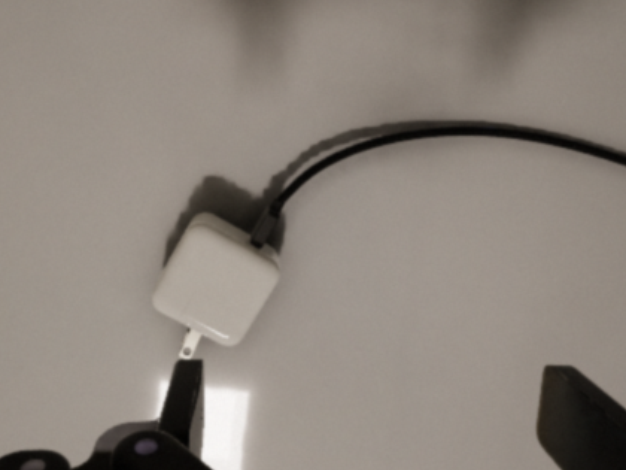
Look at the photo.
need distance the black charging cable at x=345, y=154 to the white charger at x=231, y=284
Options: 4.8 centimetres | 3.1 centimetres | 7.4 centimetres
7.4 centimetres
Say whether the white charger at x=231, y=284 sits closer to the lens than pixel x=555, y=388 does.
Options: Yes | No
No
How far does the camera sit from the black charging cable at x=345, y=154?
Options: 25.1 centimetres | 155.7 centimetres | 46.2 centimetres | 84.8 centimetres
25.1 centimetres
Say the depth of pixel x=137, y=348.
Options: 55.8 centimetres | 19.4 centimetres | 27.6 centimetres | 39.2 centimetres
27.6 centimetres
